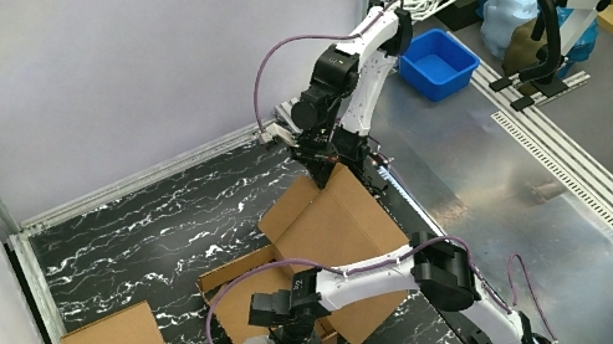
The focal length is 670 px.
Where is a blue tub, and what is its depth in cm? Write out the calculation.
Position in the image: (430, 73)
Endpoints: (417, 90), (456, 41)
Size in the image = sqrt((456 - 417)**2 + (90 - 41)**2) = 63 px
True size ~ 18.0 cm
Depth = focal length * true size / size in the image = 670 * 18.0 / 63 = 191.4 cm
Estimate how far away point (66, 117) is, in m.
1.537
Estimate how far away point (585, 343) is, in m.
1.425
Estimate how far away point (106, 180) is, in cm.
174.2
